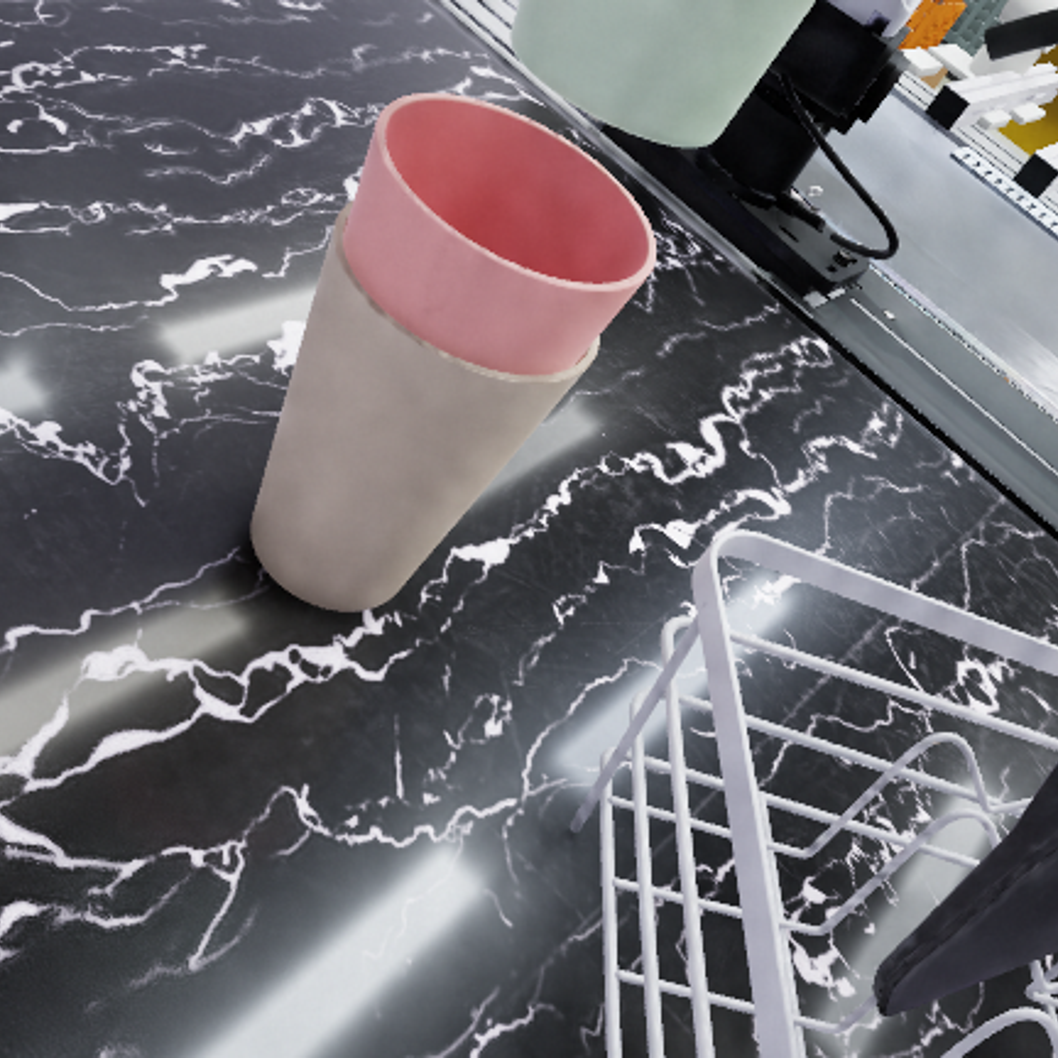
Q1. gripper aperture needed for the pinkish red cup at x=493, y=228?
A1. 8 cm

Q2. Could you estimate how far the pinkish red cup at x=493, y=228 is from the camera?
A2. 39 cm

